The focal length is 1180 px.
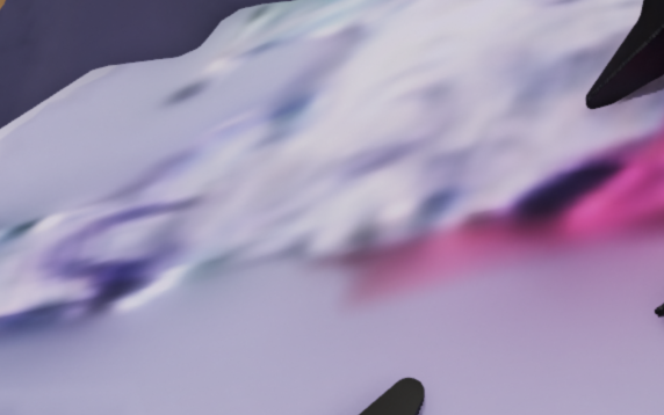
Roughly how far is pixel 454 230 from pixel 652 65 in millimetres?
67

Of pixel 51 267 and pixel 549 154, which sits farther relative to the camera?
pixel 51 267

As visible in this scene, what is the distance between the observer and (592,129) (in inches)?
12.51

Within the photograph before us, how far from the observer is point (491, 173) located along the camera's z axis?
31.8cm

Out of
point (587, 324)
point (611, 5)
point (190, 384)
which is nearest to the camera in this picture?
point (587, 324)

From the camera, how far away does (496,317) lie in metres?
0.300

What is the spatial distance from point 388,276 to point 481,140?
0.046 metres

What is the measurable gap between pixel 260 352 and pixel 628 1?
144mm

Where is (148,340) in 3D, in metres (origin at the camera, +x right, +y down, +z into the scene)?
(-0.051, 0.037, 0.323)

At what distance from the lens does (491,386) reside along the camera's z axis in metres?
0.294

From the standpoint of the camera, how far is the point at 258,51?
0.393 metres

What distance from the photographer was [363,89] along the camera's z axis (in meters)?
0.351

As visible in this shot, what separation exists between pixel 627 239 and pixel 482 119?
0.054 meters

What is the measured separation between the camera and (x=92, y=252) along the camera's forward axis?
350mm

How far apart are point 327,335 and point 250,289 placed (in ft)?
0.090

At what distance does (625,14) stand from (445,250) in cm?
8.8

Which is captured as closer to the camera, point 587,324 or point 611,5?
point 587,324

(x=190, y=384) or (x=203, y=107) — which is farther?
(x=203, y=107)

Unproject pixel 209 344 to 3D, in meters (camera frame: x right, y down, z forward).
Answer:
(-0.033, 0.037, 0.318)

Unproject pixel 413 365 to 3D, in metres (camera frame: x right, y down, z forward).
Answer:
(0.021, 0.041, 0.301)

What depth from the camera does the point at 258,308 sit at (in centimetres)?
31.9

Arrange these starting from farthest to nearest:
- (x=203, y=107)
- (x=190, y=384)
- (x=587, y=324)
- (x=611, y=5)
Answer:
(x=203, y=107) > (x=611, y=5) > (x=190, y=384) > (x=587, y=324)

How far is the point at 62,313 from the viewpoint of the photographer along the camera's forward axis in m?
0.336
